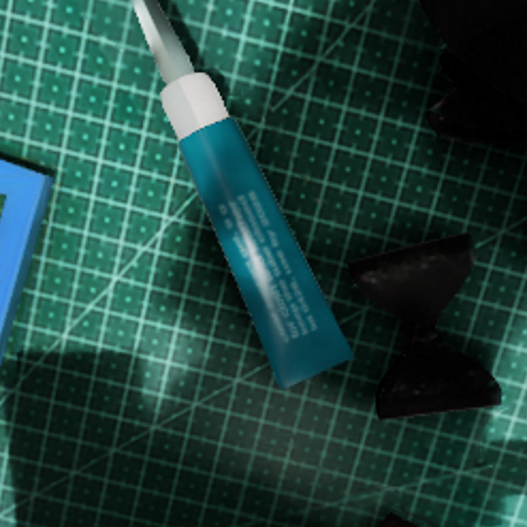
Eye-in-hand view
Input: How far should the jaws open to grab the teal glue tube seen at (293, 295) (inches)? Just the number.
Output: 0.7
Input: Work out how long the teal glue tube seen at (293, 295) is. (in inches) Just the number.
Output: 2.8
